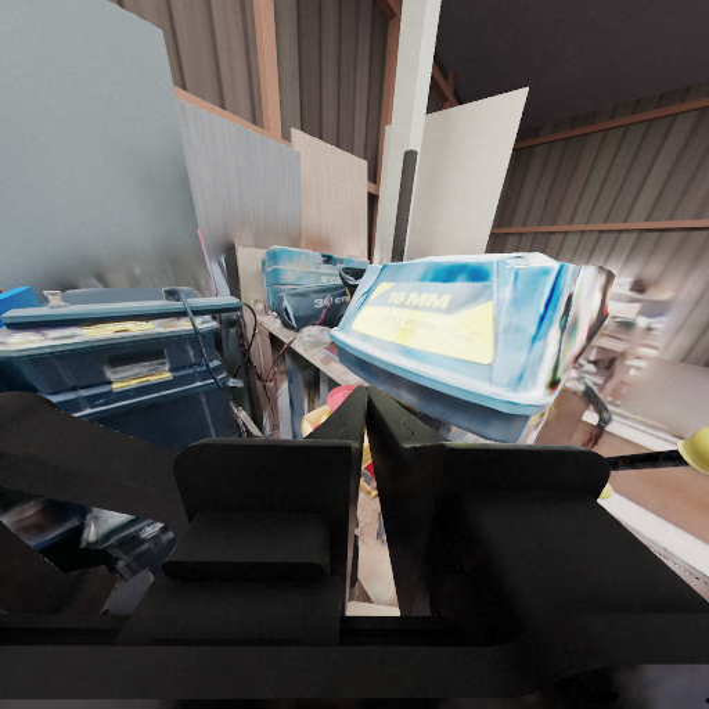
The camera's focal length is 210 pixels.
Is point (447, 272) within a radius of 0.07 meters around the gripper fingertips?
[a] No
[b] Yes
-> [a]
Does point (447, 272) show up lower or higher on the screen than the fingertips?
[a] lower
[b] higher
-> [b]
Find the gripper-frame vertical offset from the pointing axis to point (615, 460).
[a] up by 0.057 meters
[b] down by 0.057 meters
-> [b]
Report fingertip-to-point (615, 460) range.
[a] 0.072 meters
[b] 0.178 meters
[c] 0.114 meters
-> [b]
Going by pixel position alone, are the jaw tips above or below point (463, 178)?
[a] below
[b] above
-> [a]
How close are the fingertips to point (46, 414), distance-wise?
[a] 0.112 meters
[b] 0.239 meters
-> [b]
